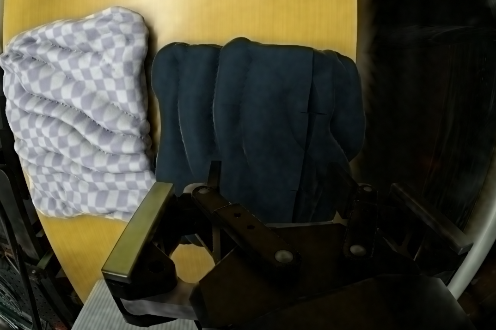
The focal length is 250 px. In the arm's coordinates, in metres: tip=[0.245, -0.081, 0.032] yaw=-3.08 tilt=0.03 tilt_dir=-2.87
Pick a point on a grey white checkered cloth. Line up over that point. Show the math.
Grey white checkered cloth: pixel (58, 81)
Going straight down, the gripper lands at: (267, 154)
Error right in the picture ≈ -0.213 m
Error up in the picture ≈ 0.062 m
Picture right, in the arm's axes = (cos(yaw), sin(yaw)) = (cos(-3.08), sin(-3.08)) = (-0.998, -0.062)
Picture up, in the arm's axes = (-sin(yaw), cos(yaw)) = (0.062, -0.998)
Move = error right * picture right + error up * picture up = -0.213 * (-0.998, -0.062) + 0.062 * (0.062, -0.998) = (0.216, -0.049) m
Target = tip + move = (0.245, -0.081) + (0.216, -0.049) = (0.461, -0.130) m
Distance to move = sqrt(0.216^2 + (-0.049)^2) = 0.221 m
Lined up before moving (within 0.02 m)? 0.221 >= 0.02, so no
